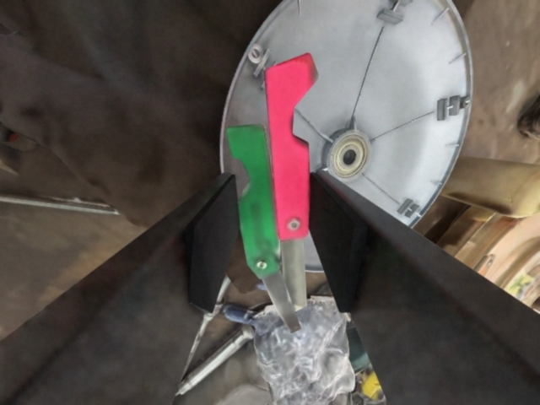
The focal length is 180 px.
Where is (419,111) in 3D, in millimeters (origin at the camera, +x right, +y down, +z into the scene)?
(124, -75, 151)

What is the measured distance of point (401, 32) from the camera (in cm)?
12.0

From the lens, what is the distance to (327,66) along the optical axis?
119 millimetres

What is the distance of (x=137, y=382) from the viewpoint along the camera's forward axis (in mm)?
26

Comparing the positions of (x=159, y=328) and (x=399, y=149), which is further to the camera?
(x=399, y=149)

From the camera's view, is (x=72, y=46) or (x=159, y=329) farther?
(x=72, y=46)

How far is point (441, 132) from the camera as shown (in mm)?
157

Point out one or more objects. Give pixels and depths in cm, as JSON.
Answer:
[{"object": "pink folding knife", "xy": [291, 79], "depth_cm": 6.8}, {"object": "silver metal tube", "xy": [240, 342], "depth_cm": 20.5}, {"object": "green folding knife", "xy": [252, 148], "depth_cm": 7.8}]

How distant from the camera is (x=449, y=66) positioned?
0.435 feet

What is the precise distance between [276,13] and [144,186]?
114 millimetres

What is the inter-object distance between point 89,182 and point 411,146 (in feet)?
0.785

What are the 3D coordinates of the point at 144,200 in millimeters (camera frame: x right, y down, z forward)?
(-77, -1, 112)

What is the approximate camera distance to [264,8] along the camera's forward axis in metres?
0.111

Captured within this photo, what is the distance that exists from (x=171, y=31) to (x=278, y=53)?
6.3 centimetres

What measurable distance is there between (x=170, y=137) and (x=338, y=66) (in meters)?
0.118

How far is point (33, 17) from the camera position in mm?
88

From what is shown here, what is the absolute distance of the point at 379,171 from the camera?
168 millimetres
